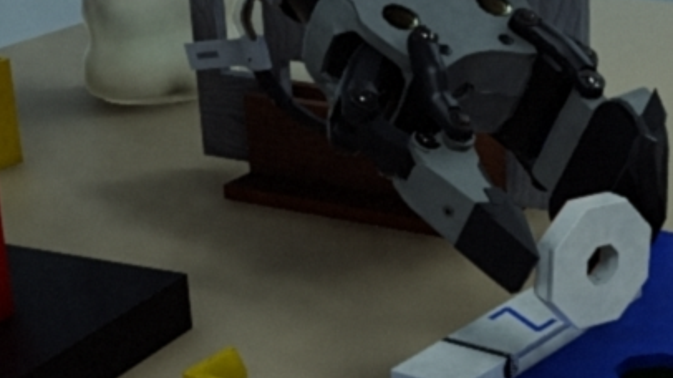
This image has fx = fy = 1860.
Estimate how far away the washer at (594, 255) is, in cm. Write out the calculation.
Actual span ~ 4.1 cm
Edge pixels: (553, 314), (631, 205)
Span in pixels = sqrt((631 - 553)**2 + (314 - 205)**2) = 134 px
Depth = focal length * actual span / span in pixels = 1860 * 4.1 / 134 = 56.9 cm
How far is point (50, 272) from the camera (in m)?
0.813
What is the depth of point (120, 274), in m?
0.807
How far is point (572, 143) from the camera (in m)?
0.616
